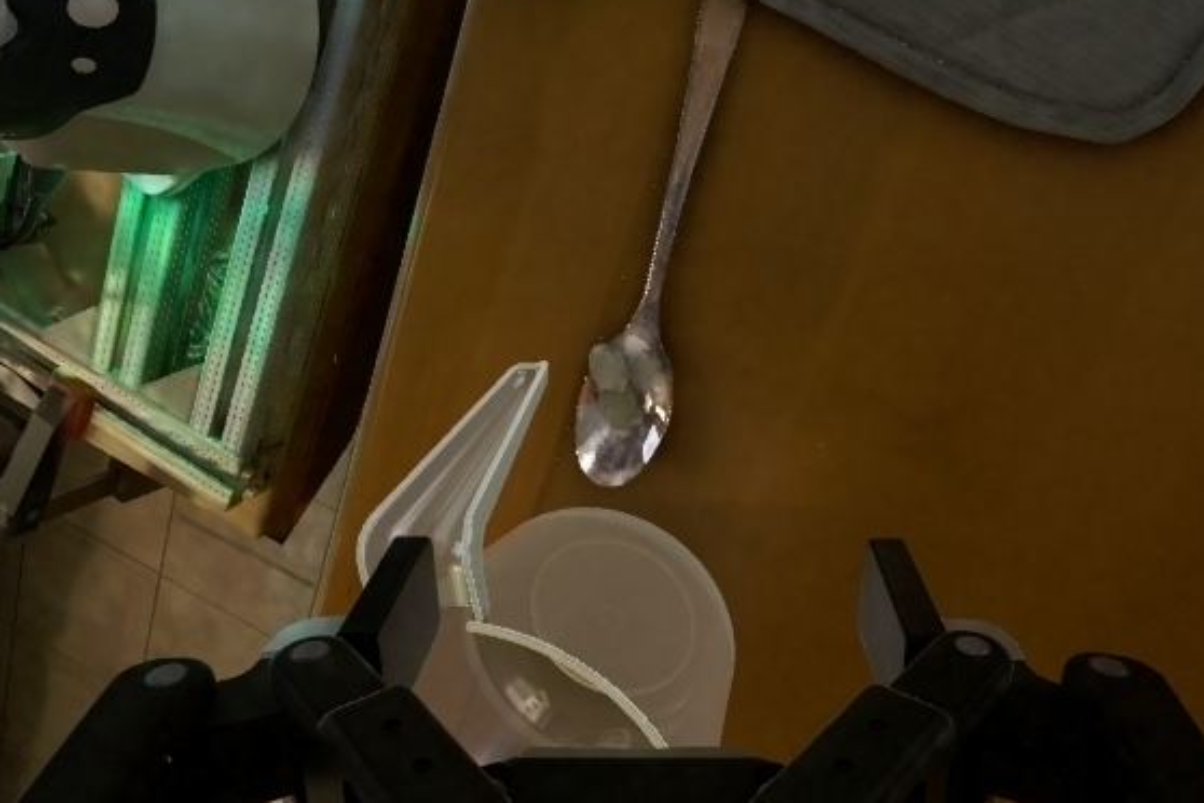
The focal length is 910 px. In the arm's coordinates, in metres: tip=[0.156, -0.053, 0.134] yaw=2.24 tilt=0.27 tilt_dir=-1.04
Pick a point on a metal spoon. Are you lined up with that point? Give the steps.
Metal spoon: pixel (603, 452)
Spot straight below the gripper: (765, 385)
Gap right in the picture ≈ -0.057 m
Gap up in the picture ≈ -0.026 m
Picture right, in the arm's axes = (cos(yaw), sin(yaw)) = (cos(2.24), sin(2.24)) = (-0.620, 0.784)
Picture up, in the arm's axes = (-sin(yaw), cos(yaw)) = (-0.784, -0.620)
Move = gap right × picture right + gap up × picture up = -0.057 × (-0.620, 0.784) + (-0.026) × (-0.784, -0.620) = (0.056, -0.029) m
New position = tip + move = (0.156, -0.053) + (0.056, -0.029) = (0.212, -0.082) m
Length of the move = √(0.056² + (-0.029)²) = 0.063 m
Lined up (within 0.02 m)? 0.063 ≥ 0.02, so no
